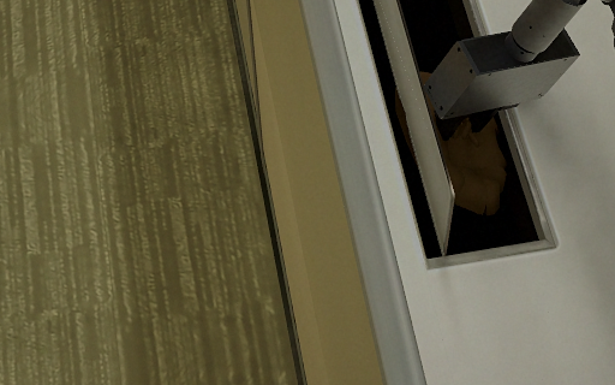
Depth estimate for the surface at (410, 166), please.
a) 0.43 metres b) 1.62 metres c) 0.83 metres
Answer: b
Is the distance from the camera to the surface at (374, 10) smaller than the distance from the camera to the surface at (549, 243)?
a) Yes b) No
Answer: b
What depth would a depth sensor at the camera report for the surface at (526, 208)?
a) 0.30 metres b) 1.51 metres c) 0.88 metres d) 0.51 metres
Answer: b
